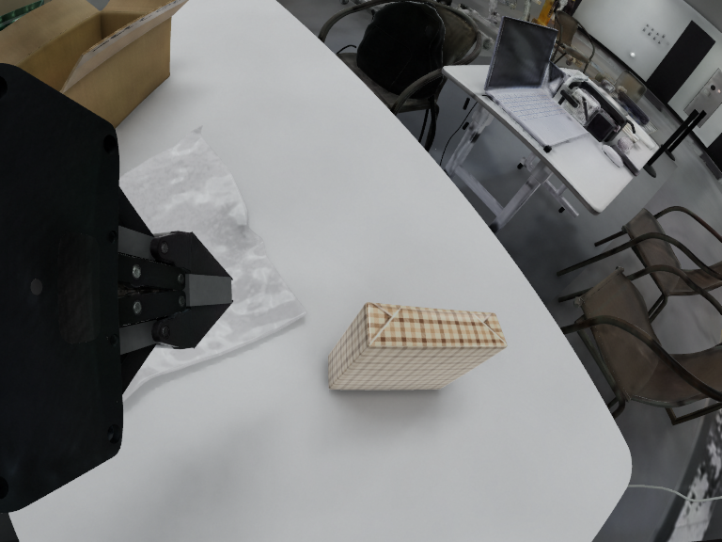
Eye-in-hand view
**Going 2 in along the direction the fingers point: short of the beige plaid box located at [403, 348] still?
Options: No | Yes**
Yes

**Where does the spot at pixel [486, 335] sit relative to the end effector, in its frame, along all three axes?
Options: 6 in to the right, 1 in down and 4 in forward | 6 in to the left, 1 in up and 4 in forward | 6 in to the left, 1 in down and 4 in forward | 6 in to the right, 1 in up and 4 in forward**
6 in to the right, 1 in down and 4 in forward

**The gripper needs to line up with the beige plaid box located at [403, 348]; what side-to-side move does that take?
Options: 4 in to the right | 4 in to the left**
4 in to the right

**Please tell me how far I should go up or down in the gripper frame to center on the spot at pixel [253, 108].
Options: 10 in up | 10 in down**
10 in up

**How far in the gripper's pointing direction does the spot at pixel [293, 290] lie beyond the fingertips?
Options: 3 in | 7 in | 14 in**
7 in

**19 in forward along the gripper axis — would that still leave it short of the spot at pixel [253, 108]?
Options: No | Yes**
No

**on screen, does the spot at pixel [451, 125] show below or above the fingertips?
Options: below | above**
above

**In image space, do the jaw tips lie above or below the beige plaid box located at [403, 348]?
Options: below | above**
above

